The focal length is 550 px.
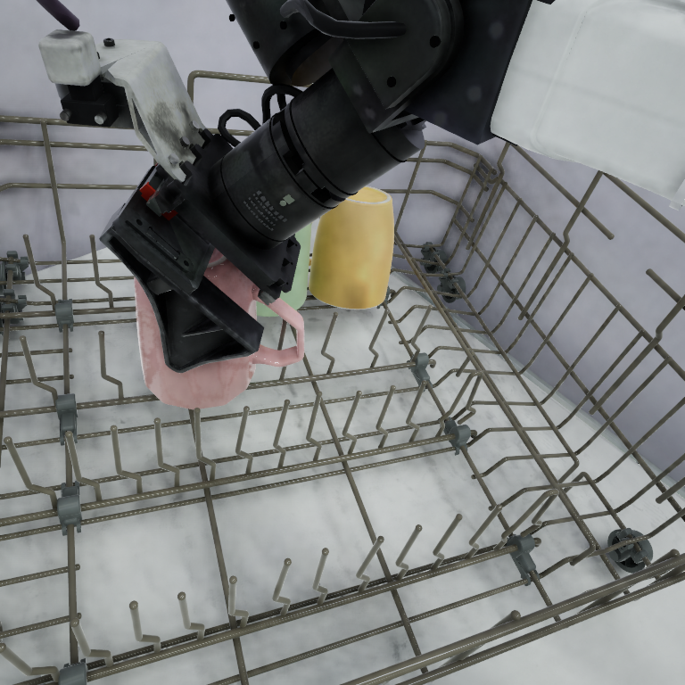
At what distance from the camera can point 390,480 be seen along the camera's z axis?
477 mm

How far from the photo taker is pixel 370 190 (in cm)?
53.1

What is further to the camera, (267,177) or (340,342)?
(340,342)

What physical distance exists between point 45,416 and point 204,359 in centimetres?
19.2

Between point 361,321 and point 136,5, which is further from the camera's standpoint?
point 361,321

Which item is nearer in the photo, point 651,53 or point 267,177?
point 651,53

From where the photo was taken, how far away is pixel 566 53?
17.6cm

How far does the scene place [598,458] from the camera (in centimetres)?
54.9

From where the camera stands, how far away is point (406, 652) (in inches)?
15.21

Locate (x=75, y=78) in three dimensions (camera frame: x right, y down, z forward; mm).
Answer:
(-119, -118, 244)

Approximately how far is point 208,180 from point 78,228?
0.338 m

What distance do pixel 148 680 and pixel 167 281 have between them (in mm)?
253

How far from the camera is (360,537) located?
43.6cm

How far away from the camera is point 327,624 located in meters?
0.387

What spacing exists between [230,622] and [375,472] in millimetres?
183

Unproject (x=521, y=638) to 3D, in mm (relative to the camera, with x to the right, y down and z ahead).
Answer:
(103, 170, 313)

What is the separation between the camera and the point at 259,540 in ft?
1.364
